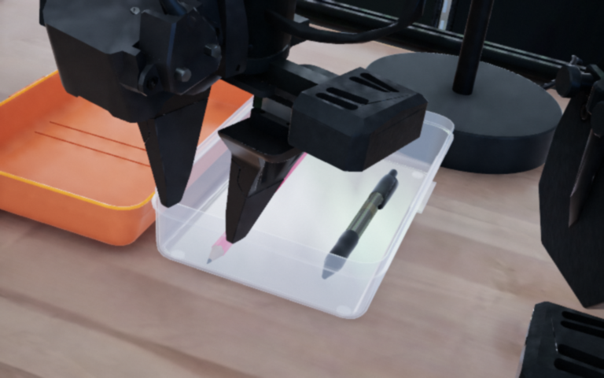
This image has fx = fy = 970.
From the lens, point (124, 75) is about 34.2cm away.
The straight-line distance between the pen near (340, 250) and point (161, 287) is 10.1cm.
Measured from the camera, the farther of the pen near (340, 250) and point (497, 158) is point (497, 158).
